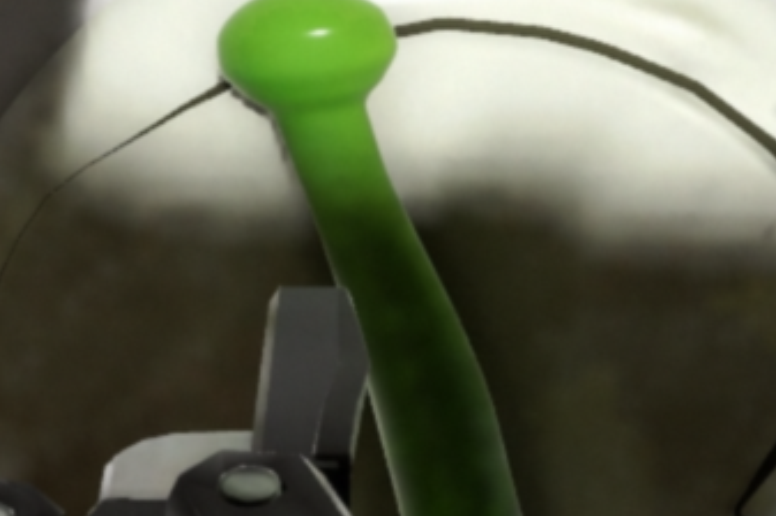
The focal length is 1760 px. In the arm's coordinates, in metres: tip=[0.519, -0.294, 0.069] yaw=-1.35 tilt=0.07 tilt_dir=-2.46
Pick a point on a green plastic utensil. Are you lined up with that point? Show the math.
Green plastic utensil: pixel (461, 480)
Going straight down, the gripper lands at: (488, 134)
Error right in the picture ≈ -0.001 m
Error up in the picture ≈ -0.045 m
Picture right, in the arm's axes = (cos(yaw), sin(yaw)) = (cos(-1.35), sin(-1.35)) = (0.219, -0.976)
Picture up, in the arm's axes = (-sin(yaw), cos(yaw)) = (0.976, 0.219)
Move = error right × picture right + error up × picture up = -0.001 × (0.219, -0.976) + (-0.045) × (0.976, 0.219) = (-0.044, -0.009) m
Target = tip + move = (0.519, -0.294) + (-0.044, -0.009) = (0.475, -0.303) m
Distance to move = √((-0.044)² + (-0.009)²) = 0.045 m
Lined up (within 0.02 m)? 0.045 ≥ 0.02, so no
